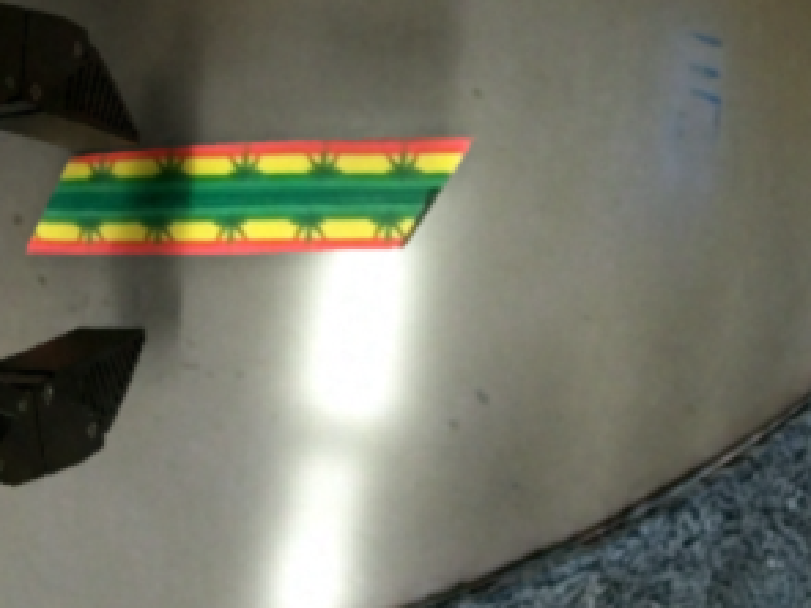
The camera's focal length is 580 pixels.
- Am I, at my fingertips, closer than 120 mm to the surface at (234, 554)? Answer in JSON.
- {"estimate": false}
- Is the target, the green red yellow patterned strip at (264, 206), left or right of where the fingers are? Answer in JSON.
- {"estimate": "right"}
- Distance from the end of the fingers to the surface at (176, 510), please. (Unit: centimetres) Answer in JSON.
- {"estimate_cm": 14.0}
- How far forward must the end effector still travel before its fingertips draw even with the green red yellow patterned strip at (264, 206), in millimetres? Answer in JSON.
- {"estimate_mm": 40}
